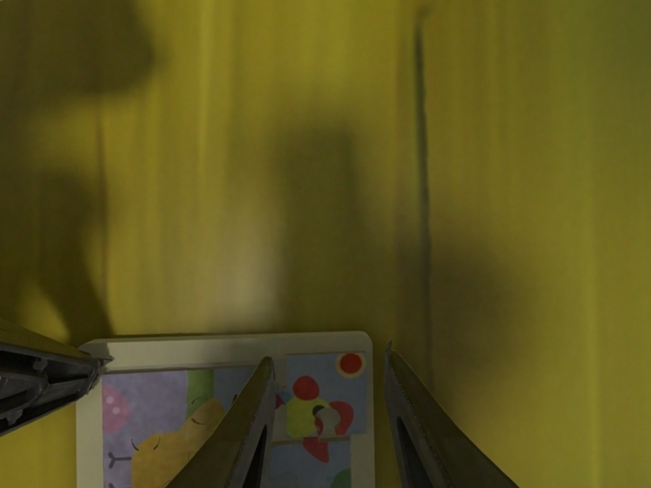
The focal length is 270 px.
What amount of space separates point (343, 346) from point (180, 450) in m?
0.070

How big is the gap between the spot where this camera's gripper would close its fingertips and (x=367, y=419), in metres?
0.027

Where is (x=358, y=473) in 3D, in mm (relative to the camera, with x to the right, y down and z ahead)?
(13, 87, 101)

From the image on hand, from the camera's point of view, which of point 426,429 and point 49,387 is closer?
point 426,429

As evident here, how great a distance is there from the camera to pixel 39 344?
7.8 centimetres

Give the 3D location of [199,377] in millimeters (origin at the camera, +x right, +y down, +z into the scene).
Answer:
(-46, 49, 97)

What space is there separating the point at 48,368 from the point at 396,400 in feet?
0.354

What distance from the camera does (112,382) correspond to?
9.5 centimetres

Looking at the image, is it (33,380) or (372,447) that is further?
(372,447)

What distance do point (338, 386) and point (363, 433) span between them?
2.0cm

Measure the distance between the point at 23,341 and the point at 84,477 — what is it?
0.060m

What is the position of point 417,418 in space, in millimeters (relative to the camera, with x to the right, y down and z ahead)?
(23, 43, 65)

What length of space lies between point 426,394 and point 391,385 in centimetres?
1.6

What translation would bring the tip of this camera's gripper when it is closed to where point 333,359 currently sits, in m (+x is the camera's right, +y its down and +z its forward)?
(0.001, -0.002, 0.000)

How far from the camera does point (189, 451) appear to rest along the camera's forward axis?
9.7 centimetres

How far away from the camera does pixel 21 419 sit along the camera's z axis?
78mm

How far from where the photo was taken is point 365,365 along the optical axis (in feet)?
0.324

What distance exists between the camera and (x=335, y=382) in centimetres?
9.8

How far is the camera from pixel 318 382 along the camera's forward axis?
98 millimetres

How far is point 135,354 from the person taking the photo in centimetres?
9.6

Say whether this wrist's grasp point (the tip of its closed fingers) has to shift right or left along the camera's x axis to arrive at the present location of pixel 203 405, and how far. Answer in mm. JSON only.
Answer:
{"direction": "left", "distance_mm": 46}

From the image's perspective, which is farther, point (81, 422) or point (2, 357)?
point (81, 422)

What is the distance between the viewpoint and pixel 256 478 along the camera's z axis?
0.250 ft
